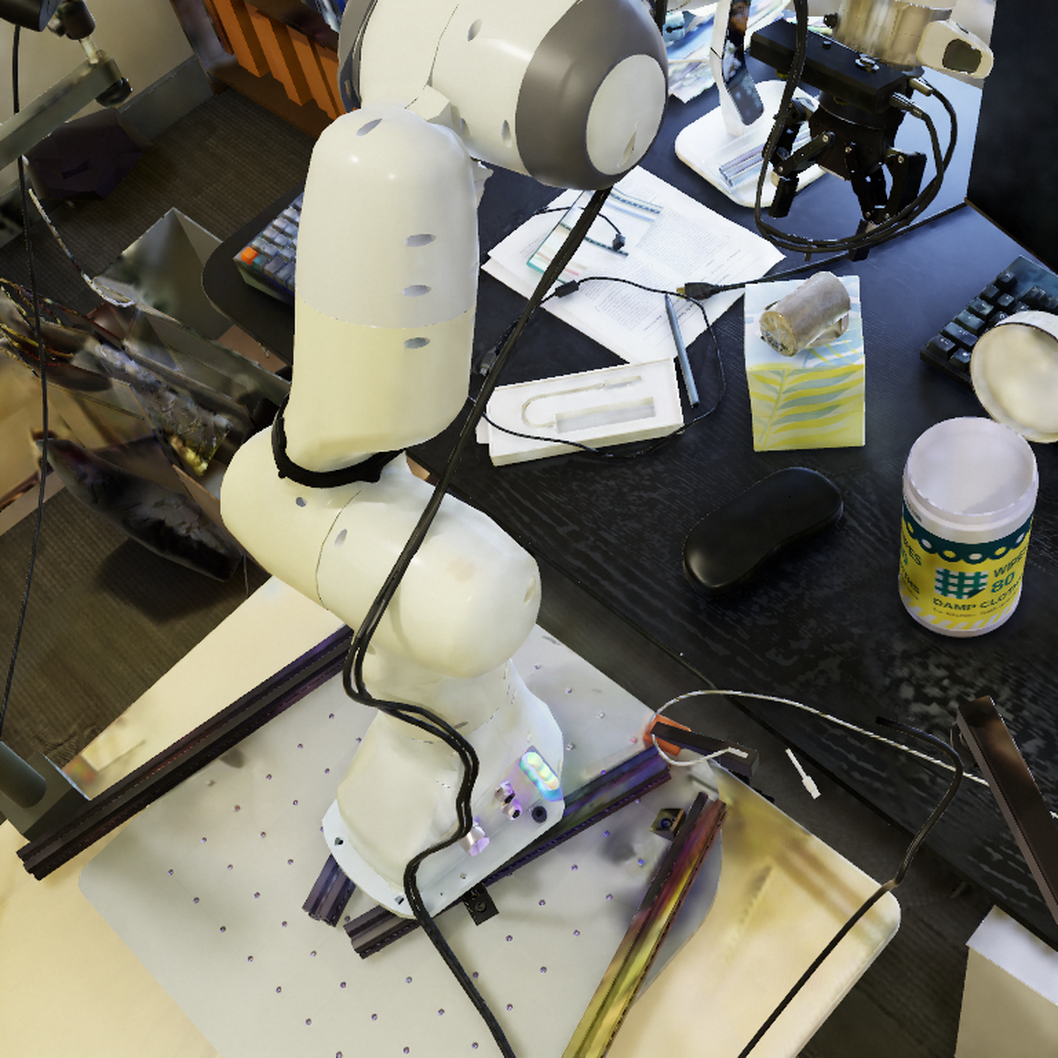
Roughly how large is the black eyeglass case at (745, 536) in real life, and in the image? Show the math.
Actual span ≈ 17.1 cm
Edge pixels: (686, 577), (830, 480)
Span in the image = √((830 − 686)² + (577 − 480)²) = 174 px
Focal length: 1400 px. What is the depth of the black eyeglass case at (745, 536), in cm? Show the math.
Distance from the camera = focal length × actual span / span in the image = 1400 × 17.1 / 174 = 137.6 cm
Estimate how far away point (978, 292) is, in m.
1.50
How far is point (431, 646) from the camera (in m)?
0.89
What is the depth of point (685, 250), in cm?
161.3
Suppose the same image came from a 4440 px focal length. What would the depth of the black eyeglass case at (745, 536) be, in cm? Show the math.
Distance from the camera = focal length × actual span / span in the image = 4440 × 17.1 / 174 = 436.3 cm
